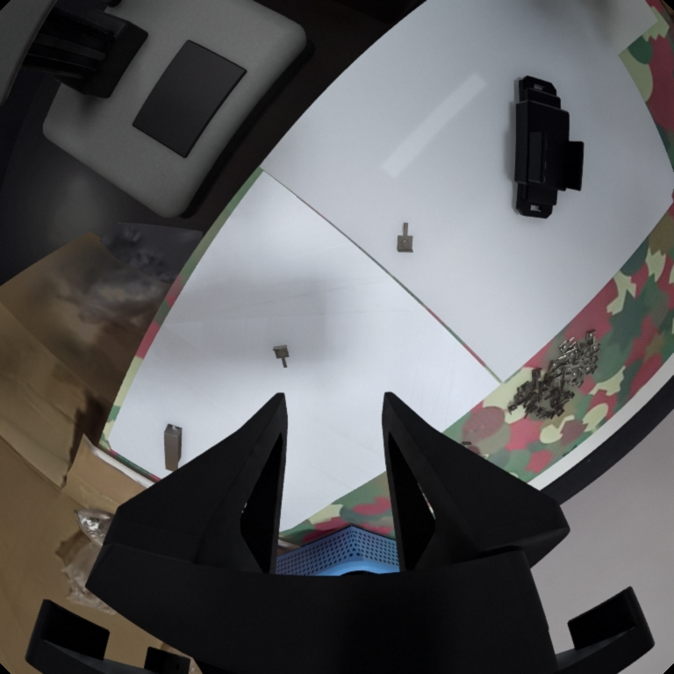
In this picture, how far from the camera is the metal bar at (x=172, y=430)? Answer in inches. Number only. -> 8.6
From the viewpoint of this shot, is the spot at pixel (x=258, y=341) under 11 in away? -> yep
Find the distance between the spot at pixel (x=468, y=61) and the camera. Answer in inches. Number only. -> 4.3
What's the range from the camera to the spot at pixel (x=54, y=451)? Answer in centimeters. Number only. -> 32.3
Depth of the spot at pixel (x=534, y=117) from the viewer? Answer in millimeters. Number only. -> 110
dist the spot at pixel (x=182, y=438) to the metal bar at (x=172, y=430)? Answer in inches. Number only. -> 0.6
